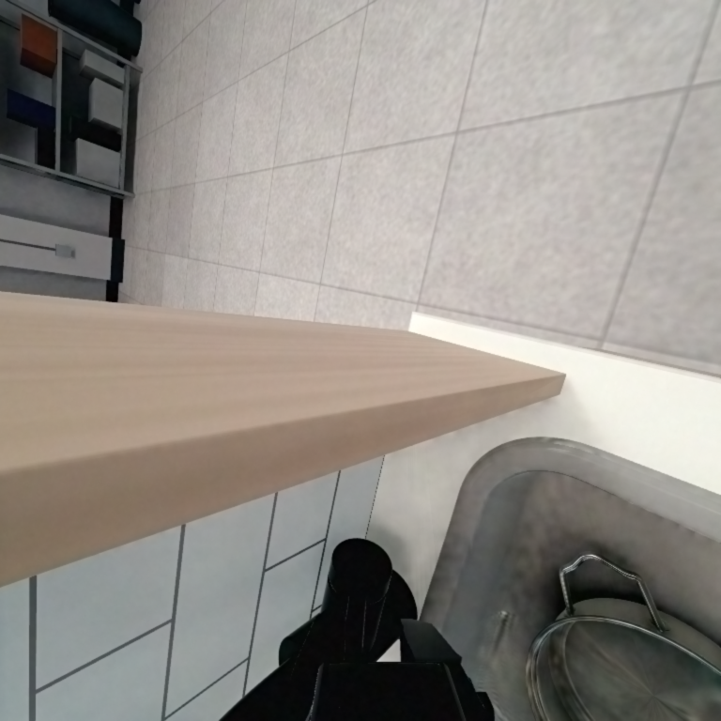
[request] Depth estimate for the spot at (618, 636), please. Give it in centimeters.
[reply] 17
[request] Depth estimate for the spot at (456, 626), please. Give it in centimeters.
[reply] 18
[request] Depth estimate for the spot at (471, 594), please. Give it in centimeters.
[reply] 18
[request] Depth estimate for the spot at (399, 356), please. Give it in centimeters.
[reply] 9
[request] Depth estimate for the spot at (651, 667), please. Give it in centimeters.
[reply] 16
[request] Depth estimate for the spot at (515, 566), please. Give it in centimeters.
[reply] 20
